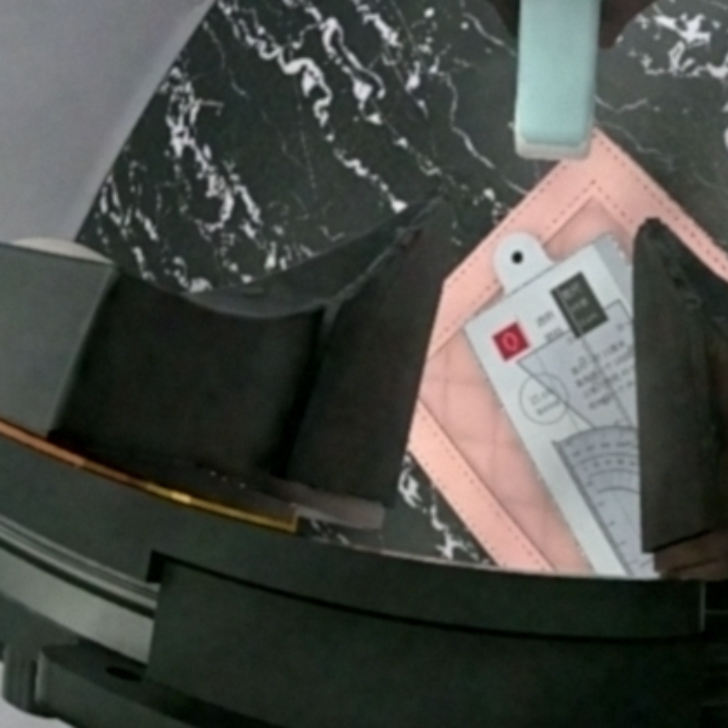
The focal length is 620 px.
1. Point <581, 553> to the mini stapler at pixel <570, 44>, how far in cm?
21.3 centimetres
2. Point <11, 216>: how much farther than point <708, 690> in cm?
63.9 centimetres
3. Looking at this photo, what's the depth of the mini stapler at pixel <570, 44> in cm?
13.0 centimetres
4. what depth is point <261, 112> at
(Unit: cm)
51.3 centimetres
